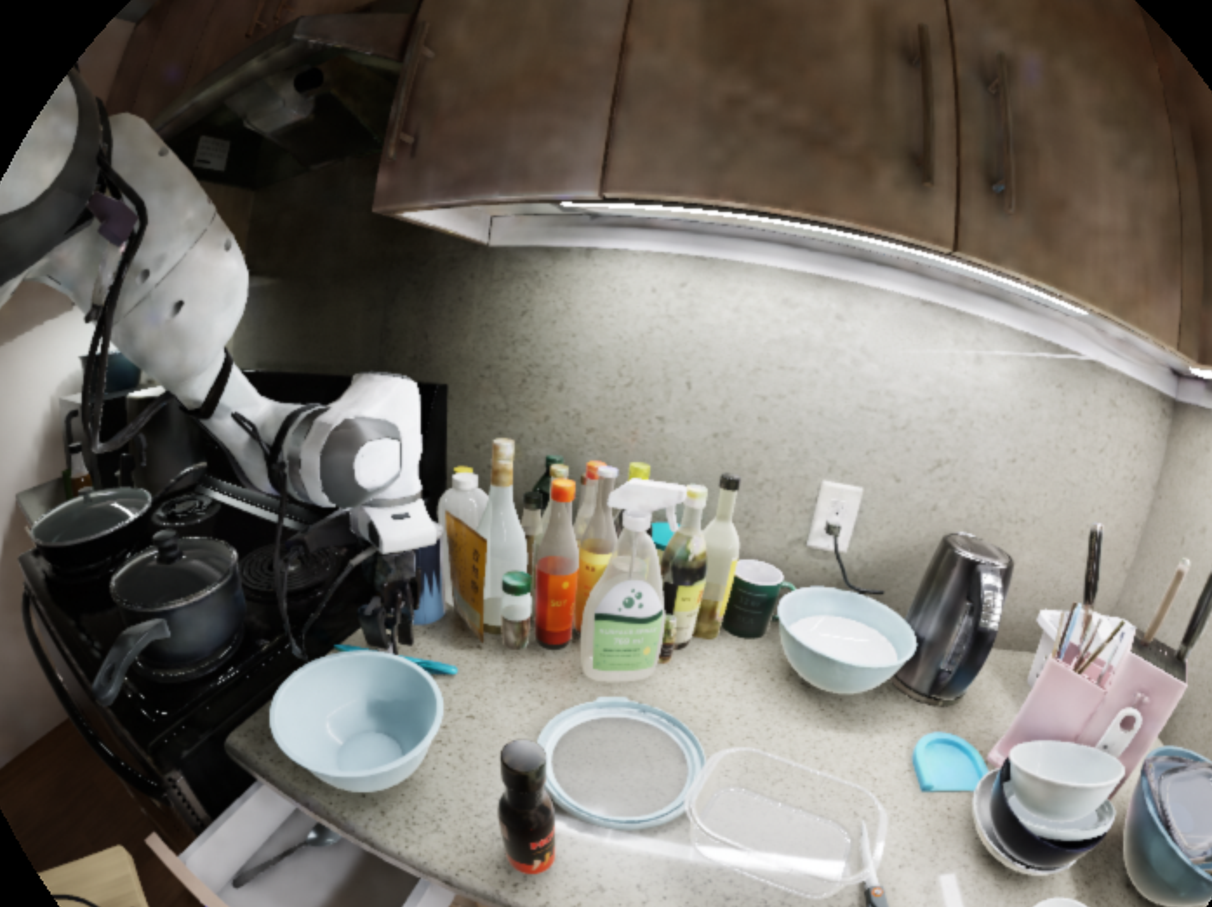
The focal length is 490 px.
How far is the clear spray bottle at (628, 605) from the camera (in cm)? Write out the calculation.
Actual size ≈ 9.7 cm
Edge pixels: (586, 605), (663, 605)
Size in the image = 663 − 586 = 77 px
Distance = focal length × actual size ÷ size in the image = 490 × 9.7 ÷ 77 = 61.7 cm
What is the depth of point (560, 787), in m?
0.436
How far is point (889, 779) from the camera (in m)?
0.466
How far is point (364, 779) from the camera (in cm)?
33.2
